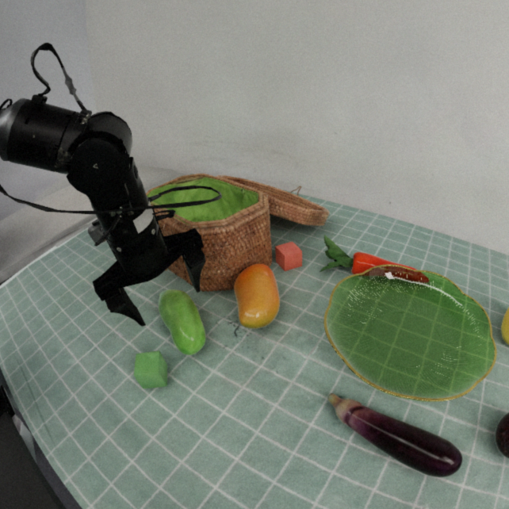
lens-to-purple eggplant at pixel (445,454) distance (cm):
23.4
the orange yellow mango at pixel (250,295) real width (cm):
6.1
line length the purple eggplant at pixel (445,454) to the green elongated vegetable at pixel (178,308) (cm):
36.5
